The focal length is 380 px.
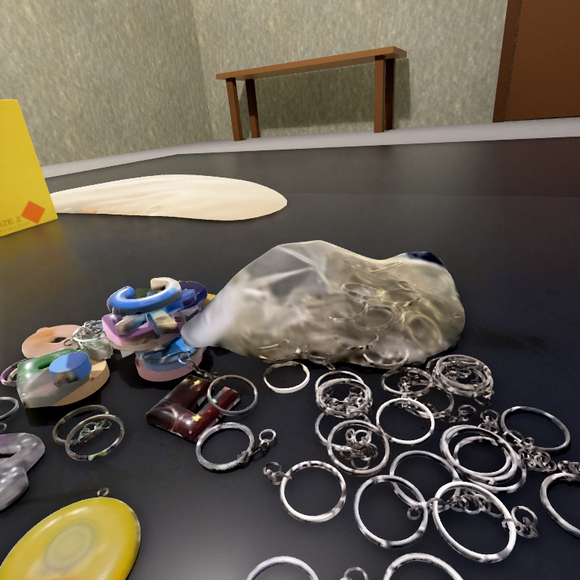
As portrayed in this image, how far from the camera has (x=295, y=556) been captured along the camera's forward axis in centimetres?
13.8

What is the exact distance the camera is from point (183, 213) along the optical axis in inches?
25.70

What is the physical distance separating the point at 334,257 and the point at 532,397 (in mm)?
155

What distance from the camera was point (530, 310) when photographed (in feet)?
0.920

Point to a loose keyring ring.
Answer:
(356, 472)

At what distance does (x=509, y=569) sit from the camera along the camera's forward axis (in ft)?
0.422

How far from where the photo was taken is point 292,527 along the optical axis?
0.484ft

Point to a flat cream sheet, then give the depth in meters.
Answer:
[97, 198], 0.847 meters

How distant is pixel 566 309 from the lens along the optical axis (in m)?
0.277

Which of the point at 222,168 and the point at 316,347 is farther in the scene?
the point at 222,168

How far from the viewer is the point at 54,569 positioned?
13.5cm

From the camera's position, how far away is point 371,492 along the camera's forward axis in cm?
15.8

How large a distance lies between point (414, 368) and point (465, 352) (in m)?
0.042

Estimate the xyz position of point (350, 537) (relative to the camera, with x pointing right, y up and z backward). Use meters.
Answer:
(0.023, -0.092, -0.142)

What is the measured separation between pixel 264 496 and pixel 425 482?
0.223 ft

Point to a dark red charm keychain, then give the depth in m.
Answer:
(171, 414), 0.201 m

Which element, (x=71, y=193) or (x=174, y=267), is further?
(x=71, y=193)

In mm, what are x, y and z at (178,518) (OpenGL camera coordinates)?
(-45, -93, -155)

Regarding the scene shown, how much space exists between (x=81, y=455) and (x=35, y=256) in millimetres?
426

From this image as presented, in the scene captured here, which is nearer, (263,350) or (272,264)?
(263,350)
